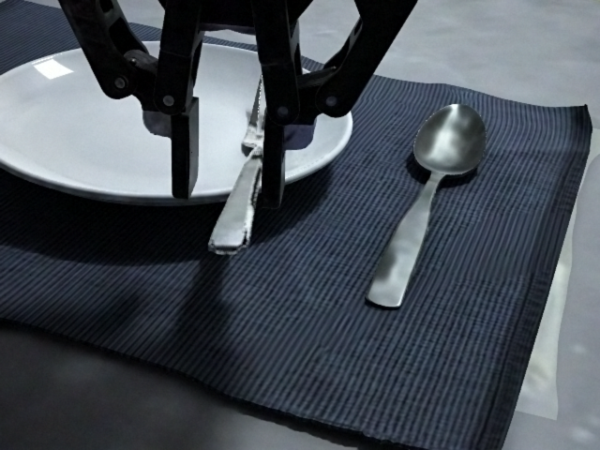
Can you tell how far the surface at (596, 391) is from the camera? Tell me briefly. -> 0.387 metres, roughly.
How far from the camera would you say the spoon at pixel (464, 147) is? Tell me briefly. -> The camera is 0.548 metres from the spoon at pixel (464, 147).
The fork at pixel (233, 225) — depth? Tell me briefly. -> Roughly 0.407 metres.
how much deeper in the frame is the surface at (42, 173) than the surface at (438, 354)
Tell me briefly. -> By about 0.073 metres.
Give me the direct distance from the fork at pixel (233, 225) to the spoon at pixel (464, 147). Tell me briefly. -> About 0.188 metres apart.
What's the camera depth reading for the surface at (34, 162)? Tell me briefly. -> 0.486 metres.
